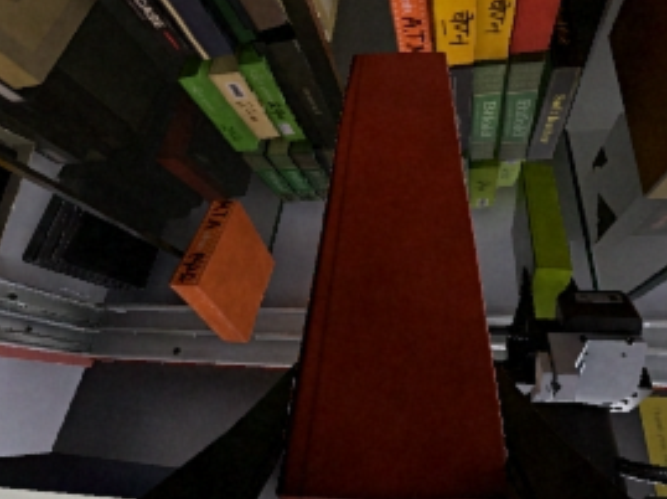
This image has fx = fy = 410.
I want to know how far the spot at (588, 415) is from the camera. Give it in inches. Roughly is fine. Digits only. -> 10
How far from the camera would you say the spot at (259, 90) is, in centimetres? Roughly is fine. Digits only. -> 38
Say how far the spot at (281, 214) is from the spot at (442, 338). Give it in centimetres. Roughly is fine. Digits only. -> 56
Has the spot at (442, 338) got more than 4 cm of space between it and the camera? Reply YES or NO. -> YES.
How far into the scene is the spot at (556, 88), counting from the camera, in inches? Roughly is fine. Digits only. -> 12
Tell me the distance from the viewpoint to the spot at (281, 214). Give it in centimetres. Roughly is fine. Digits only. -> 61
